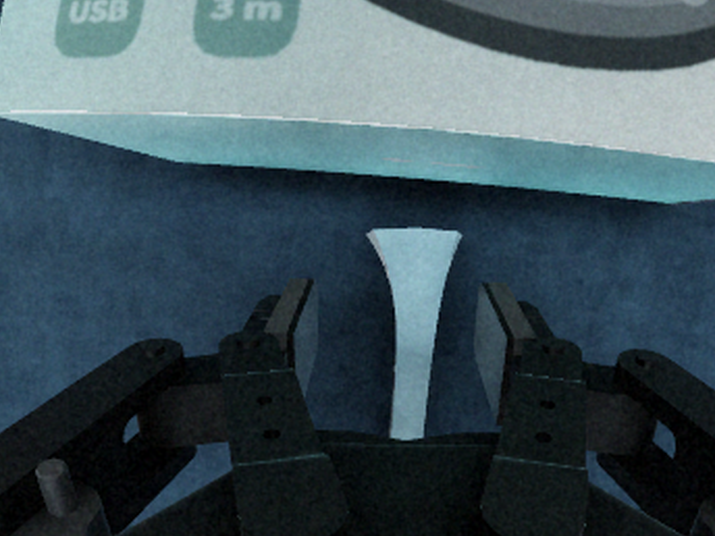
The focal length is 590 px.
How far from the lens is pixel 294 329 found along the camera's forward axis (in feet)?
0.409

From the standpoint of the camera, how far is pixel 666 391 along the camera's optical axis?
0.095 meters

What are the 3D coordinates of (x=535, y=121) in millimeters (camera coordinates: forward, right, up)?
(85, 27, 22)

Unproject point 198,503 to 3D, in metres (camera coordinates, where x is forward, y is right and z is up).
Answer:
(0.072, -0.021, -0.031)

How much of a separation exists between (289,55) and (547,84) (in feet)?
0.132

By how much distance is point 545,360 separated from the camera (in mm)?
109

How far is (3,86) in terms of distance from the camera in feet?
0.297

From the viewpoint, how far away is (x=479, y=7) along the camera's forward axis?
0.085m

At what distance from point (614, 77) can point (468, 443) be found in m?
0.062

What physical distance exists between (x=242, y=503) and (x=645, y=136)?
7.8 centimetres

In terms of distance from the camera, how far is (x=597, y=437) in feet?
0.357

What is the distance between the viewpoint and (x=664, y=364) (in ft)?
0.344

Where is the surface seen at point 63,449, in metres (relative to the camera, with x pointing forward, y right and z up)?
(0.080, -0.045, -0.028)

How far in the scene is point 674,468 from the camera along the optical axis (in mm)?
90

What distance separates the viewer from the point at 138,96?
8.9cm
